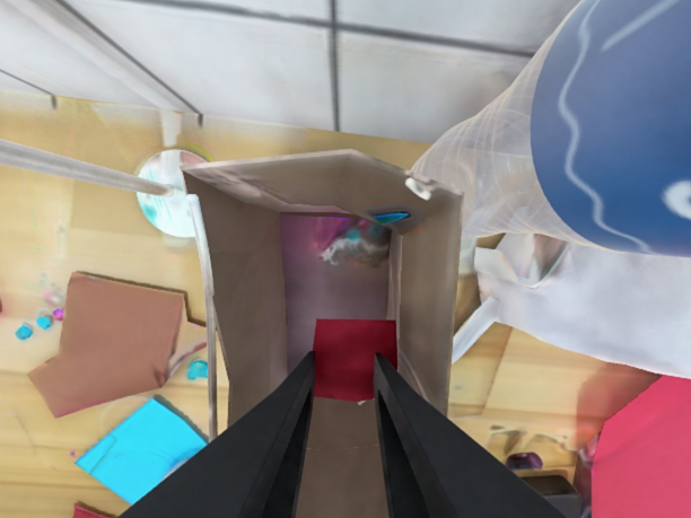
How far away from the viewer does the brown paper sheet at (99, 350) sit? -> 17.3 cm
what's the gap in depth from the red paper scrap at (343, 379) to the white stand at (167, 212) -> 5.7 cm
Distance, the white stand at (167, 212) to the brown paper sheet at (99, 350)? -> 12.8 cm
which is nearer, the spot at pixel (484, 308) or the spot at pixel (344, 471) -> the spot at pixel (344, 471)
